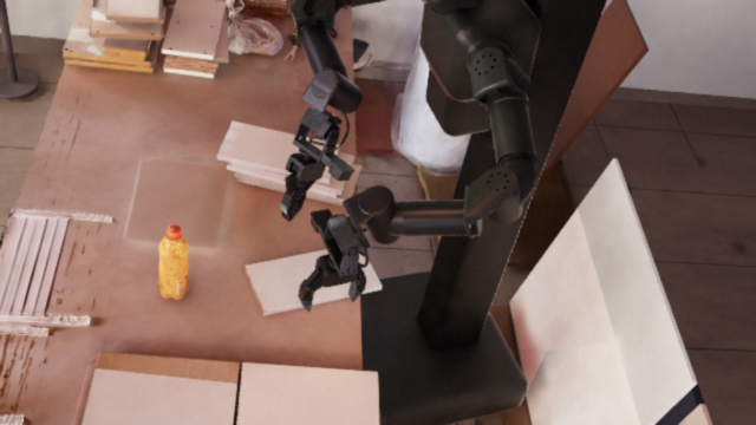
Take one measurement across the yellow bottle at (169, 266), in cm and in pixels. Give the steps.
Physical size ≈ 6.2 cm
Opposite edges: (159, 266), (188, 266)
Apparent size = 188 - 159 = 29 px
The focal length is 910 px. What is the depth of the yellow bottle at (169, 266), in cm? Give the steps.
Distance from the camera = focal length · physical size / apparent size = 910 · 6.2 / 29 = 194.6 cm
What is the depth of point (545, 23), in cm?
216.3
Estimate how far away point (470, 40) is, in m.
2.060
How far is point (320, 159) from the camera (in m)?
2.166
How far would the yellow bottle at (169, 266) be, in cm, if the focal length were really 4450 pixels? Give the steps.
Distance from the camera = focal length · physical size / apparent size = 4450 · 6.2 / 29 = 951.4 cm
